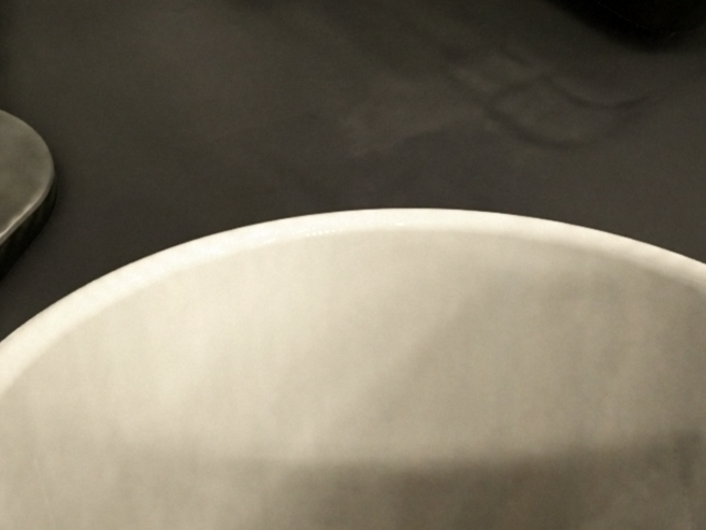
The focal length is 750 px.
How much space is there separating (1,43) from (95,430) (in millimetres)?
269

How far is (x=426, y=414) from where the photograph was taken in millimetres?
113

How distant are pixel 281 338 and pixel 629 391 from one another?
4.7 centimetres

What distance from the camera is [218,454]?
10.4cm

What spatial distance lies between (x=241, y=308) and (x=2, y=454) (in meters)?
0.04

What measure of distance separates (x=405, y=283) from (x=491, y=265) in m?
0.01

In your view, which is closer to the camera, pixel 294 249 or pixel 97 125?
pixel 294 249

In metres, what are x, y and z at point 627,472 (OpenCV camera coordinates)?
(0.038, 0.028, 0.100)

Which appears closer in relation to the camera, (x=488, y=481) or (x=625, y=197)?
(x=488, y=481)

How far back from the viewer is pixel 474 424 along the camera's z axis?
113 millimetres

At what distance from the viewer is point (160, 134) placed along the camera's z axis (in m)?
0.28

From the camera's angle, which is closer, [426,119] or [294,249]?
[294,249]

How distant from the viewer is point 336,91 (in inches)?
11.51

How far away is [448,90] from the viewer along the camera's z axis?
0.966 feet

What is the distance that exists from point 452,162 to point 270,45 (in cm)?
9.6

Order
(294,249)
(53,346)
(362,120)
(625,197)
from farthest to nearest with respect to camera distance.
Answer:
(362,120), (625,197), (294,249), (53,346)

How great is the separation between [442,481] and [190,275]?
55 mm

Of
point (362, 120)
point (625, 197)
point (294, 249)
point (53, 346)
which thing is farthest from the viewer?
point (362, 120)

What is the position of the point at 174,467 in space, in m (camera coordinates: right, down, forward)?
(-0.024, 0.027, 0.098)

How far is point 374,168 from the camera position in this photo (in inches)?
10.52

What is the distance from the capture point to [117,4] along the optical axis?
32.3 centimetres

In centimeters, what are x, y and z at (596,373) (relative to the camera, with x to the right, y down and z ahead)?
(3.3, 1.5, 9.9)

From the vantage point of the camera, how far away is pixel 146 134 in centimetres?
27.5
